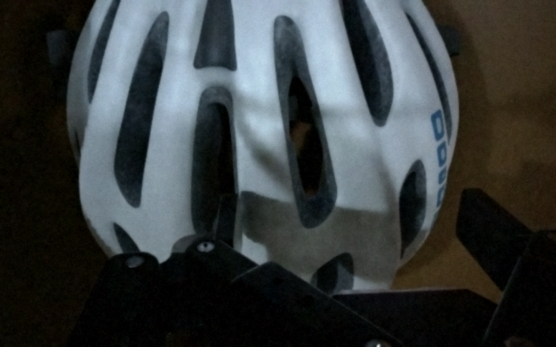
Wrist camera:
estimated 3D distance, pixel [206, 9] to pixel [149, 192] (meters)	0.076
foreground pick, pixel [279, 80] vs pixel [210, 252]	pixel [210, 252]
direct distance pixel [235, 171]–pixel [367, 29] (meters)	0.076
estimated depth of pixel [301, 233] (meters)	0.167
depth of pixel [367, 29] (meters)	0.162
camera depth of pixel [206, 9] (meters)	0.150
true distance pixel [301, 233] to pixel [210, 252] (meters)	0.064
